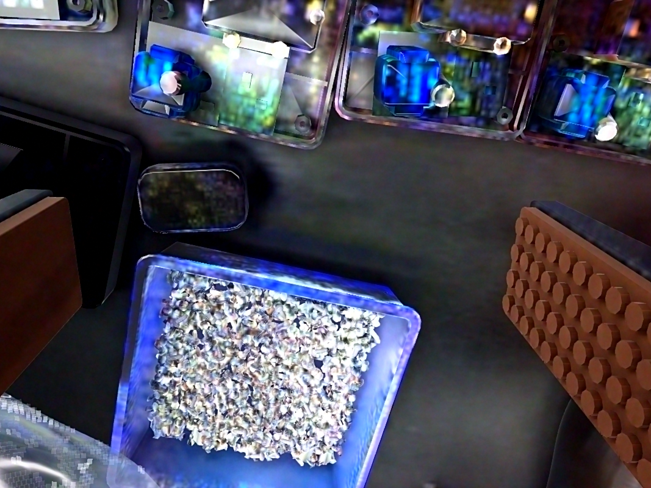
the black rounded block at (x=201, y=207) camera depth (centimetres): 20.9
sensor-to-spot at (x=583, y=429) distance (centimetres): 22.7
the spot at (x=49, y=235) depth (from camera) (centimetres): 7.8
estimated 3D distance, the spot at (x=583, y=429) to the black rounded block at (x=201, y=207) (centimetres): 19.1
